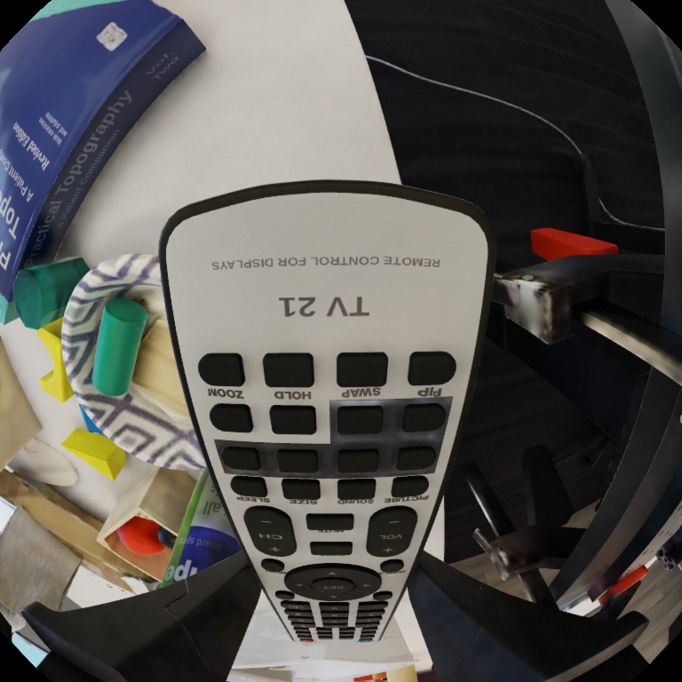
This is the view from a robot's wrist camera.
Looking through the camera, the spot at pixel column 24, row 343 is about 18.1 cm away.
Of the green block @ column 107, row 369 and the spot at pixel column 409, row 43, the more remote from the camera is the spot at pixel column 409, row 43.
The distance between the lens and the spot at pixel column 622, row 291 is 8.4 cm.
